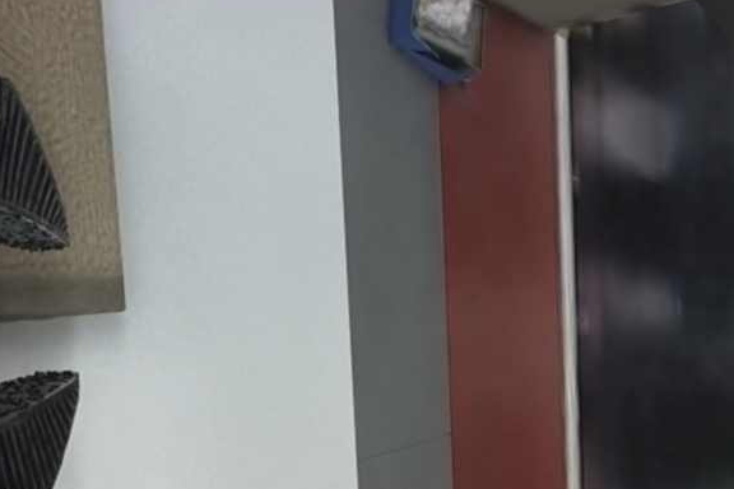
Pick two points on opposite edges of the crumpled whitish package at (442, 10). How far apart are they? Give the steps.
Physical size ≈ 14.0 cm
Edges: (419, 2), (471, 20)
Size in pixels = √((471 − 419)² + (20 − 2)²) = 55 px
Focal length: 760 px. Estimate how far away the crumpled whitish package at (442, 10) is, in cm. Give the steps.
Depth = focal length × physical size / size in pixels = 760 × 14.0 / 55 = 193.5 cm
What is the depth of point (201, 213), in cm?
28.0
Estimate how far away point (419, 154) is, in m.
1.914
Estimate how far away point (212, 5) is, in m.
0.284
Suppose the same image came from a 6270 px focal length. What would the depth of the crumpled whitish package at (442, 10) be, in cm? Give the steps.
Depth = focal length × physical size / size in pixels = 6270 × 14.0 / 55 = 1596.0 cm
